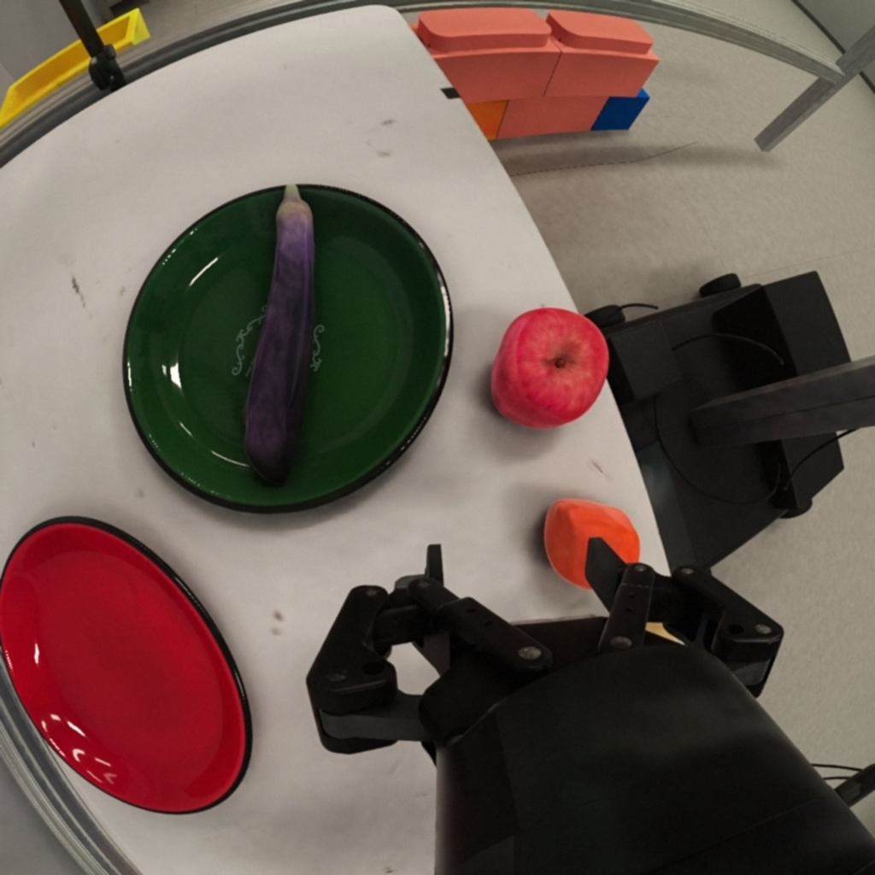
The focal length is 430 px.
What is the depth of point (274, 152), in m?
0.292
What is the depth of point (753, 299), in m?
0.650
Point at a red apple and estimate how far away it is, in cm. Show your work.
Location: (549, 345)
Edge pixels: (497, 351), (603, 387)
Size in the image = √((603 - 497)² + (387 - 351)²) = 112 px
Real size ≈ 6.5 cm
Depth = focal length × real size / size in the image = 430 × 6.5 / 112 = 25.0 cm
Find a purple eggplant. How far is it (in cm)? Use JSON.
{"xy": [271, 441], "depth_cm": 23.8}
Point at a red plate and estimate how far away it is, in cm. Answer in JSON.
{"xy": [103, 700], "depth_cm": 23.3}
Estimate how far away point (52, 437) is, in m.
0.252
